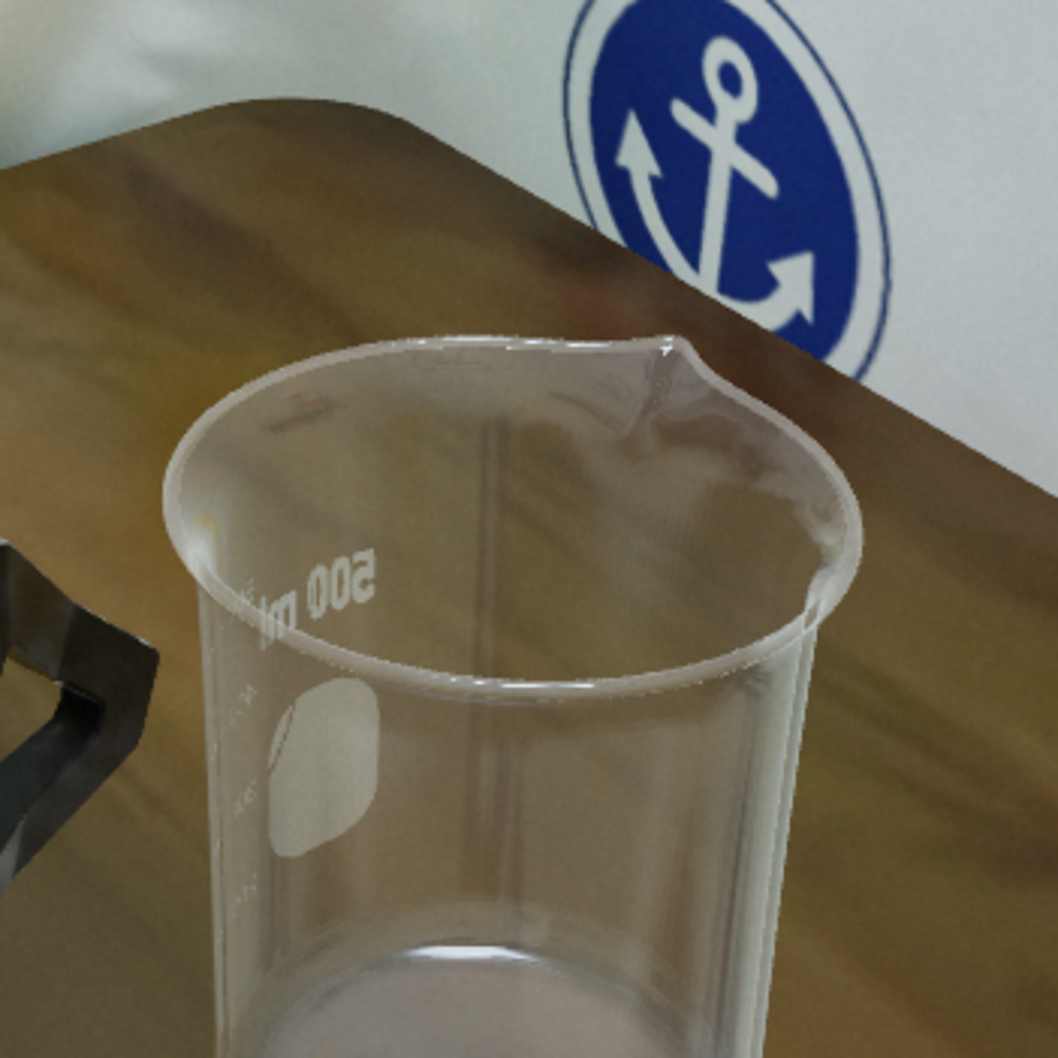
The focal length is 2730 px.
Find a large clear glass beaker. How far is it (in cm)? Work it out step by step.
Position in the image: (565, 712)
Edges: (201, 696), (807, 696)
Size in the image = 807 - 201 = 606 px
Actual size: about 8.5 cm
Depth = focal length * actual size / size in the image = 2730 * 8.5 / 606 = 38.3 cm
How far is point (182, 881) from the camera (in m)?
0.505
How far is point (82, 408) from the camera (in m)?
0.654
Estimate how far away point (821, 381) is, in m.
0.655
